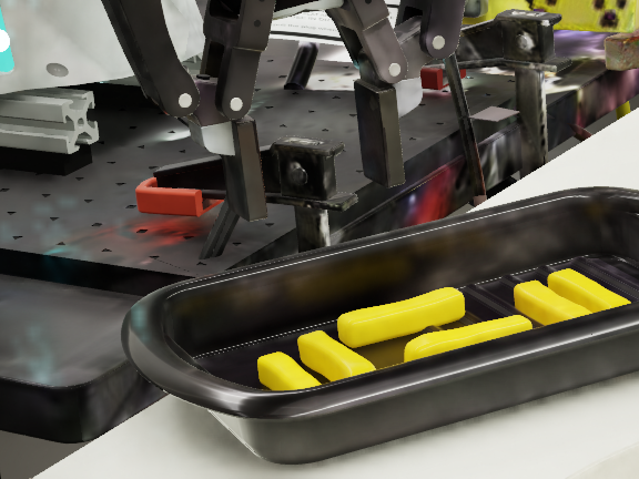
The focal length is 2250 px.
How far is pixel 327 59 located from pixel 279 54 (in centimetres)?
3.6

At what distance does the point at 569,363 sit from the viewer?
0.831 m

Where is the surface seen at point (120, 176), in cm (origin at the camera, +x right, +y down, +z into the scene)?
(-9.8, -3.1, 110.7)

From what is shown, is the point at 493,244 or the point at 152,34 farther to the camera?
the point at 493,244

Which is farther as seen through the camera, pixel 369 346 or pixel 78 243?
pixel 78 243

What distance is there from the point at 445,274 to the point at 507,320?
0.235 ft

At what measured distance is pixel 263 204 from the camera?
0.797 m

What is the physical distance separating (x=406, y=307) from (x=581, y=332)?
4.22 inches

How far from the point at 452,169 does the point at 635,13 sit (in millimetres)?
175

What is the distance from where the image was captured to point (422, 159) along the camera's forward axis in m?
1.100

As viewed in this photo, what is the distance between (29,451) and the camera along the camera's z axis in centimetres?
275.9

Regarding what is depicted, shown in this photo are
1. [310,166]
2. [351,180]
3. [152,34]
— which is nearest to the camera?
[152,34]

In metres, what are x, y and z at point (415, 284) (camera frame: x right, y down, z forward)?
(0.040, 0.019, 0.940)

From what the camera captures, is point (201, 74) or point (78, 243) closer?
point (201, 74)

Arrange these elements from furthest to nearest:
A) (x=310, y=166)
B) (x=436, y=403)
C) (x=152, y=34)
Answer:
(x=310, y=166) > (x=436, y=403) > (x=152, y=34)

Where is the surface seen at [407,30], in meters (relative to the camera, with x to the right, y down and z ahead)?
(0.032, -0.076, 0.813)

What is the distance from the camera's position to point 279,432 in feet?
2.612

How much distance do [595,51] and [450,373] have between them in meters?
0.531

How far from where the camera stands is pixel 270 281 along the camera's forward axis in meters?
0.912

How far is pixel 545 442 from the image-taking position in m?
0.800

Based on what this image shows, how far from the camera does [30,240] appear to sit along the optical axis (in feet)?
3.379

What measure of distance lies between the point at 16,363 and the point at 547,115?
0.383 m

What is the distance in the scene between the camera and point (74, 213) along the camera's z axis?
1.060 meters
